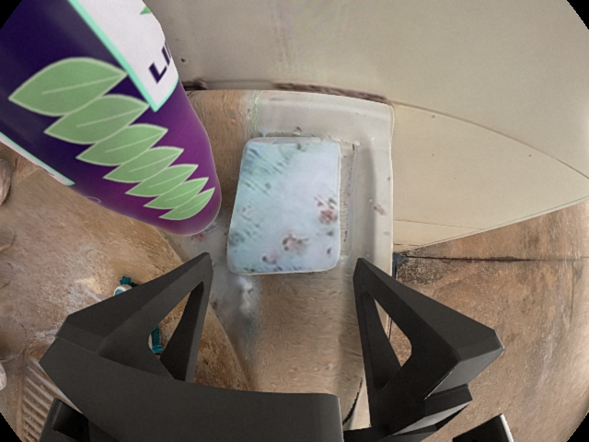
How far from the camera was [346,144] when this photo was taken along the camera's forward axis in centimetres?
14.6

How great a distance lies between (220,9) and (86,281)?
441mm

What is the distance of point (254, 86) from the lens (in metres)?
0.134

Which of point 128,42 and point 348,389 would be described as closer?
point 128,42

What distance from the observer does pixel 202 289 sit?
103 mm

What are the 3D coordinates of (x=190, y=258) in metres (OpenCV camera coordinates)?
(-0.065, 0.023, 0.140)

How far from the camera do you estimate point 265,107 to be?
129 millimetres

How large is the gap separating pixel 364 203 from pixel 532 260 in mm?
1777

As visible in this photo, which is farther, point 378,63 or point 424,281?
point 424,281

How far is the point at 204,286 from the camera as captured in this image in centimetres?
10.4

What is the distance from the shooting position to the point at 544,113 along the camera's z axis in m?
0.090

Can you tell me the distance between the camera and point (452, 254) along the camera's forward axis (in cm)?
101.6

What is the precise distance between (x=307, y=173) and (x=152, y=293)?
0.308 ft

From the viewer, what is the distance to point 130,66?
0.038 meters

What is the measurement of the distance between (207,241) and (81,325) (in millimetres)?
104

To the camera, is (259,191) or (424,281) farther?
(424,281)

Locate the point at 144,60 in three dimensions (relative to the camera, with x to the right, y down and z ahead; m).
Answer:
(-0.036, -0.038, 0.041)
